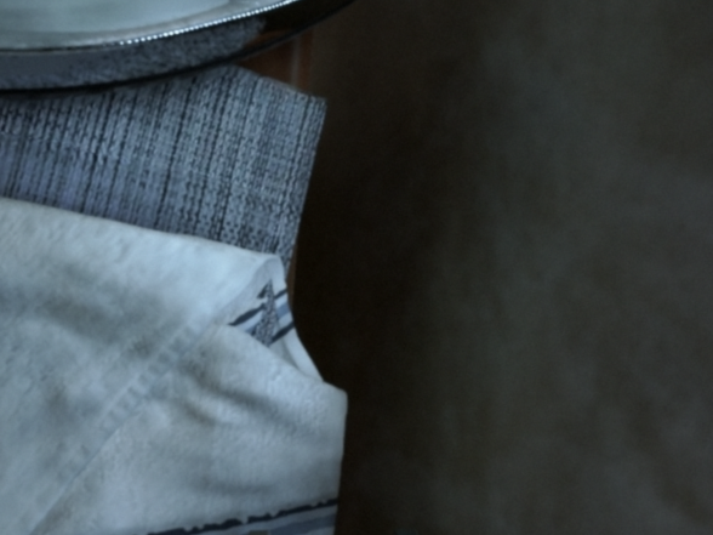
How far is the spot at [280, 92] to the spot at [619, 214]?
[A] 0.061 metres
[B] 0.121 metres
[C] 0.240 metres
[B] 0.121 metres
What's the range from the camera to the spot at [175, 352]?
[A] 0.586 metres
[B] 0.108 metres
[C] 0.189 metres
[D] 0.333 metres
[C] 0.189 metres
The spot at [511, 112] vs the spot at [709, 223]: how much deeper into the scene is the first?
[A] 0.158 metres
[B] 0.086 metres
[B] 0.086 metres
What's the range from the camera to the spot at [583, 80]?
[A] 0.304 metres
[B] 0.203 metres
[B] 0.203 metres
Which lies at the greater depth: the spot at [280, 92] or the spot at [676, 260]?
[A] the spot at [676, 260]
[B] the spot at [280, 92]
[B] the spot at [280, 92]
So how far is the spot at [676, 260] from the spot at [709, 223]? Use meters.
0.012 metres
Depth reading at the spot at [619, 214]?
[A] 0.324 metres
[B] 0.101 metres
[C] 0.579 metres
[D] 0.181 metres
[D] 0.181 metres
